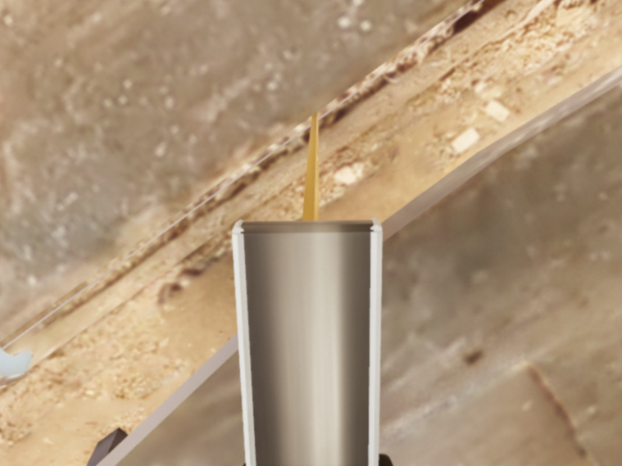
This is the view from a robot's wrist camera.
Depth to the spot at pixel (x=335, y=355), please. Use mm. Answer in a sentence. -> From the look of it, the spot at pixel (x=335, y=355) is 61 millimeters from the camera.
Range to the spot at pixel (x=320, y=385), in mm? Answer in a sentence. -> The camera is separated from the spot at pixel (x=320, y=385) by 62 millimeters.
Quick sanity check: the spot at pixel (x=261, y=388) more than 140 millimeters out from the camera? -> no
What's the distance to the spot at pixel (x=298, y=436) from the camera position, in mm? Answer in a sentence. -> In camera coordinates, the spot at pixel (x=298, y=436) has a depth of 64 millimeters.
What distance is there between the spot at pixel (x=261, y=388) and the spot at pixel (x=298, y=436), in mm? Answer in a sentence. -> In the real scene, the spot at pixel (x=261, y=388) and the spot at pixel (x=298, y=436) are separated by 7 millimeters, point to point.
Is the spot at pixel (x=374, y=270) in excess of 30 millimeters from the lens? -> yes
